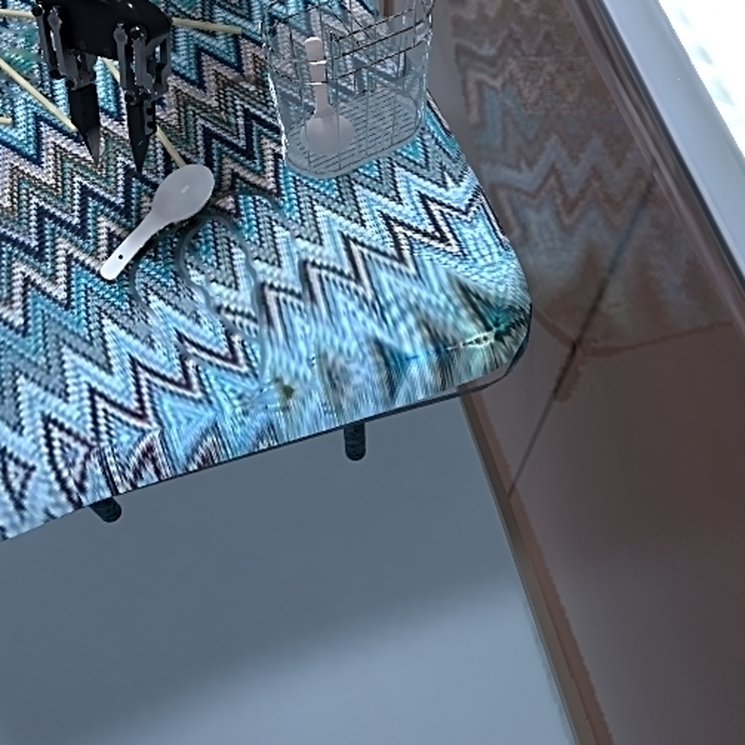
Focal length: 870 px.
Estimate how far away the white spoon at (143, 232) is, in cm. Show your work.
Physical size ≈ 13.5 cm
Opposite edges: (102, 274), (208, 168)
Size in pixels = sqrt((208 - 102)^2 + (274 - 168)^2) = 150 px
Depth = focal length * physical size / size in pixels = 870 * 13.5 / 150 = 78.3 cm
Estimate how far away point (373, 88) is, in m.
0.844
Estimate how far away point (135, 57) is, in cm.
59.0
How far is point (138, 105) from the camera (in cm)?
62.3
